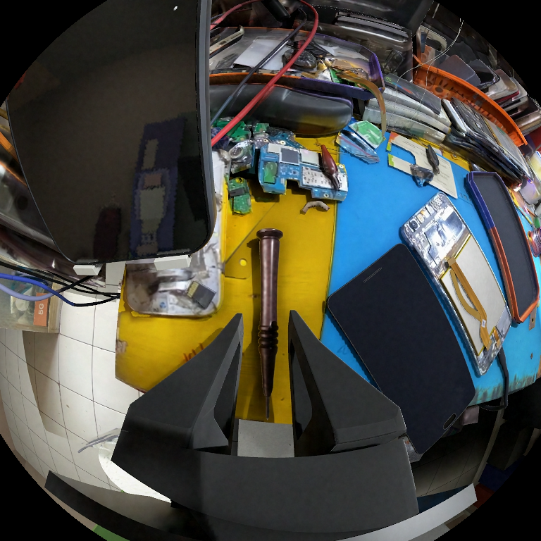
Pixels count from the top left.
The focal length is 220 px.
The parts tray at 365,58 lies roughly 26.0 cm from the fingertips.
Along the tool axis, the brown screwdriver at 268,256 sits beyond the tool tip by 2.9 cm.
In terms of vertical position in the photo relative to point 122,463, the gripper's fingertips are further up.
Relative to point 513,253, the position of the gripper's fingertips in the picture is lower.
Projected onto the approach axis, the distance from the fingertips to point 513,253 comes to 4.7 cm.
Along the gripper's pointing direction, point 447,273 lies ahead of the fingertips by 2.8 cm.
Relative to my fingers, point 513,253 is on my right.
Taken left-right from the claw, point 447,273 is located 14.0 cm right.
